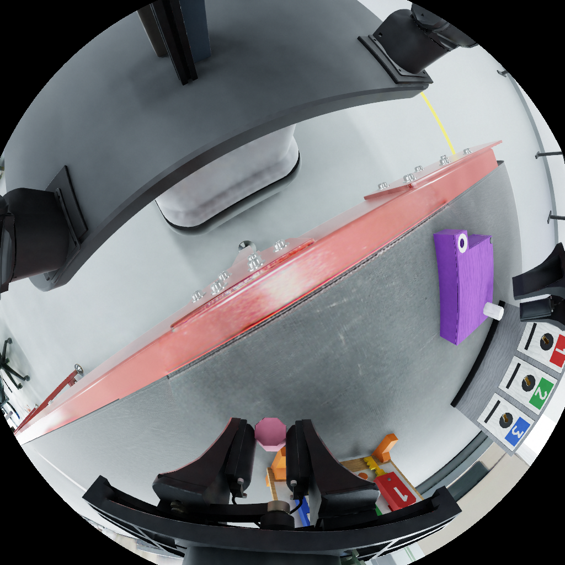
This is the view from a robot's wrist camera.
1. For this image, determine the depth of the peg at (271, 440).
Approximately 10.0 cm.
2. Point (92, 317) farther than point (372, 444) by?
Approximately 59.7 cm.
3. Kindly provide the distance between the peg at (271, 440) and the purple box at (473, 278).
Approximately 24.7 cm.
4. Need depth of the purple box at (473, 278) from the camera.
Approximately 16.8 cm.
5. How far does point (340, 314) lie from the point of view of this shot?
Approximately 18.1 cm.
